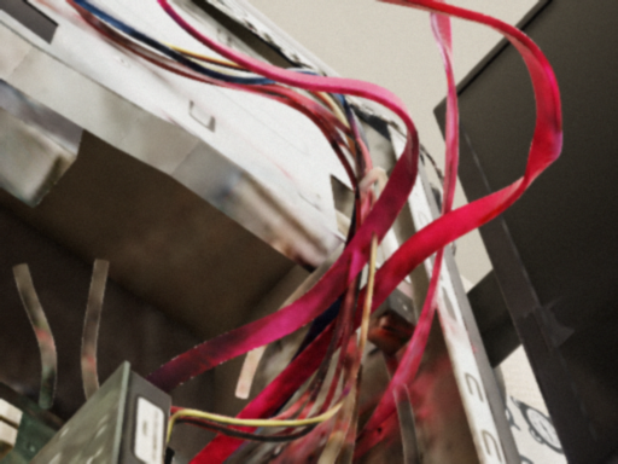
How far away does the surface at (222, 140) sit from the point where this was shot? I'd say 369 millimeters.
How far away does the surface at (331, 207) sit from the point where this was shot? I'd say 395 millimeters.
How far away does the surface at (122, 42) sit from the point where this was shot? I'd say 364 millimeters.
How far away does the surface at (54, 119) sit from the point where this was shot? I'd say 353 millimeters.
How far away does the surface at (477, 54) sit from the point where this was shot? I'd say 1678 millimeters.
How far away does the surface at (616, 278) sit from the point where this was shot? I'd say 619 millimeters.
How far off is the surface at (563, 404) from whoever took this picture? Estimated at 586 millimeters.
What's the spatial distance between the surface at (563, 404) and the surface at (54, 119)? roughly 329 millimeters
